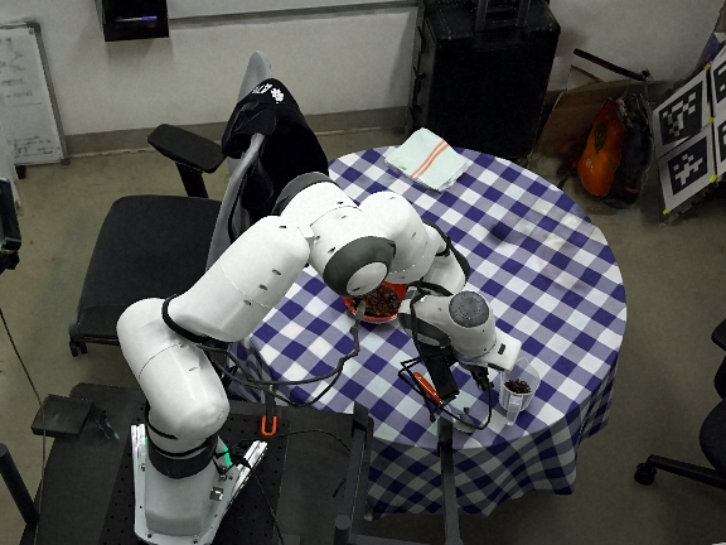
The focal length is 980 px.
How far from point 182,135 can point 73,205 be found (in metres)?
0.894

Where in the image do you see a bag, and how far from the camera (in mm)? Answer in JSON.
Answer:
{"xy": [616, 163], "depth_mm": 3333}

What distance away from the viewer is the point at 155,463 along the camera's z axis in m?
1.654

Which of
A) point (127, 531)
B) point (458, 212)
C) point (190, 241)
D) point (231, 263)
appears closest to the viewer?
point (231, 263)

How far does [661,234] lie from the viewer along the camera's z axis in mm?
3460

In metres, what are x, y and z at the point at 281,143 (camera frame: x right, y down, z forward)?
(-0.193, -0.306, 2.323)

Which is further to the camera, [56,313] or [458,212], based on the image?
[56,313]

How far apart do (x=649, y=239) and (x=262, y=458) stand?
6.688 ft

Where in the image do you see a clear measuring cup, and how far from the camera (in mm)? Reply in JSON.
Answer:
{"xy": [513, 403], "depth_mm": 2038}

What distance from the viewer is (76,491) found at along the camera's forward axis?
1.796m

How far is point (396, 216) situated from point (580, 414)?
2.850 ft

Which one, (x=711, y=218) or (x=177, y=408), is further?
(x=711, y=218)

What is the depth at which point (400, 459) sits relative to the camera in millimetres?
2102

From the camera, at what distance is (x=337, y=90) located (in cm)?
358.2

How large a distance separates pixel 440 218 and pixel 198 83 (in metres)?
1.359

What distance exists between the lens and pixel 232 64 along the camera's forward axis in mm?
3412

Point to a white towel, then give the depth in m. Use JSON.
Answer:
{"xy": [432, 163], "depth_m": 2.544}

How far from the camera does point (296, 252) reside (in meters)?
1.416

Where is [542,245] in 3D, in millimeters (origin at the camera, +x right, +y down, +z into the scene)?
(438, -66, 2424)

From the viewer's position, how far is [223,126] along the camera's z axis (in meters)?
3.609
